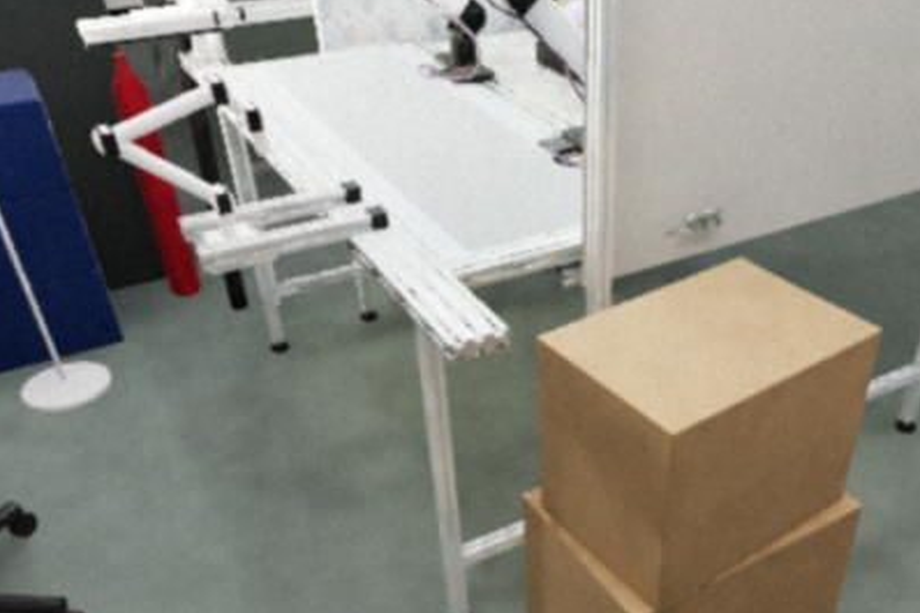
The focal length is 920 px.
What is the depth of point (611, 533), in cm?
131.1
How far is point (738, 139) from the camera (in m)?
1.54
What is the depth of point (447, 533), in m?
1.68
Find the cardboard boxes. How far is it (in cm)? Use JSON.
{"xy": [690, 405], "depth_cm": 114.5}
